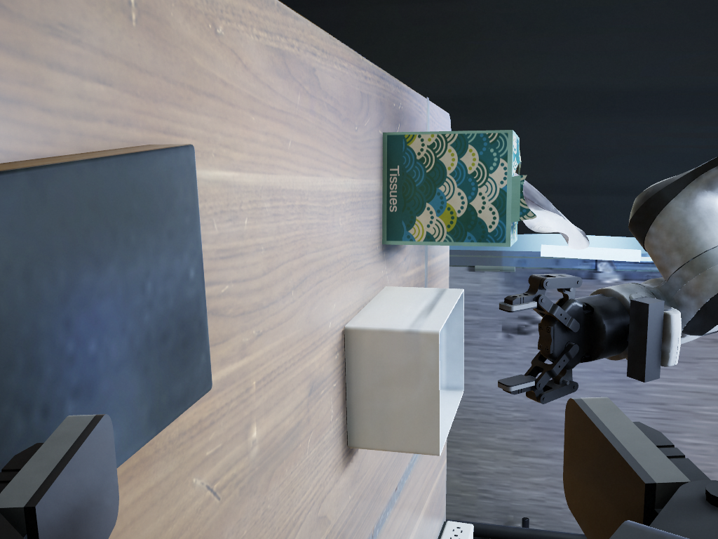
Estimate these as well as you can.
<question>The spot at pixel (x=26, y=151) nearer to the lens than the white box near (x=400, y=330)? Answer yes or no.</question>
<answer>yes</answer>
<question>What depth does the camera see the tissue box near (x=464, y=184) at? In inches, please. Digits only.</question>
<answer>29.3</answer>
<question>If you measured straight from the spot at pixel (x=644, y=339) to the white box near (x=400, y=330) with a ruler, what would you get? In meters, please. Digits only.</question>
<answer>0.353</answer>
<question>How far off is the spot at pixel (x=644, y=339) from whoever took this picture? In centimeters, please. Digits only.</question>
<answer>84.7</answer>
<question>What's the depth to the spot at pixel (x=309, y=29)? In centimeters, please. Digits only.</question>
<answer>54.2</answer>
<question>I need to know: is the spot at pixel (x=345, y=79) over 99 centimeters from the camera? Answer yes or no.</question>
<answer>no</answer>
